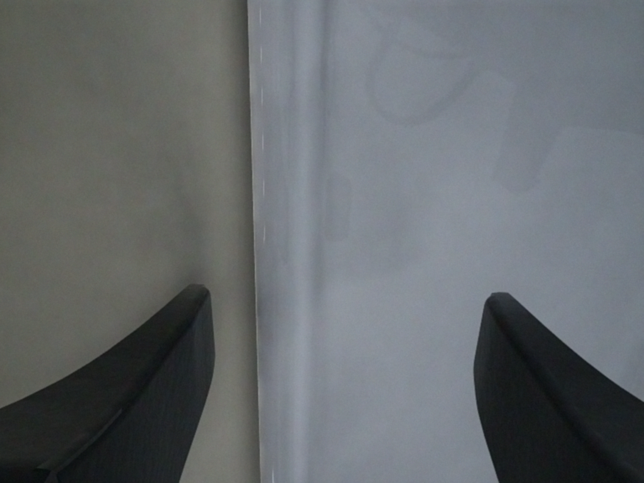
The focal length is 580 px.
Operator: At what distance from the camera does the spot at pixel 568,51 appear?
A) 152 mm
B) 42 mm
C) 80 mm
D) 292 mm
Robot: A) 152 mm
Operator: At what distance from the camera does the spot at pixel 268,479 appear?
A) 156 mm
B) 294 mm
C) 83 mm
D) 44 mm
Robot: A) 156 mm
Operator: At what distance from the camera does the spot at pixel 626,85 appear?
A) 55 mm
B) 169 mm
C) 97 mm
D) 32 mm
Robot: B) 169 mm
Operator: At what distance from the camera does the spot at pixel 599,347 appear?
A) 229 mm
B) 1023 mm
C) 2161 mm
D) 484 mm
Robot: A) 229 mm
Operator: At what distance from the camera does the spot at pixel 502,95 appear?
A) 80 mm
B) 148 mm
C) 277 mm
Robot: B) 148 mm
